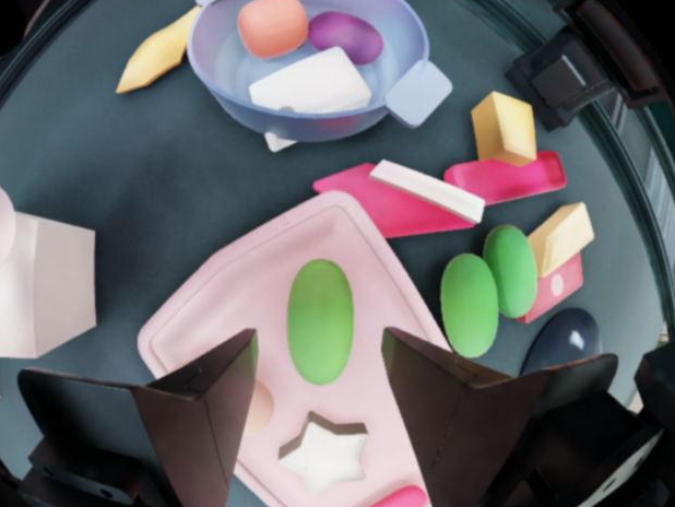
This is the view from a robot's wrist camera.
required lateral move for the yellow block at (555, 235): Right.
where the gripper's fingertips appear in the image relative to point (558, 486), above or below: Above.
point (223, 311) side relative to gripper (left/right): Left.
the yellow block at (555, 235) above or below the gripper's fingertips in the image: Above.
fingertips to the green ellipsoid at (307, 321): 24mm.
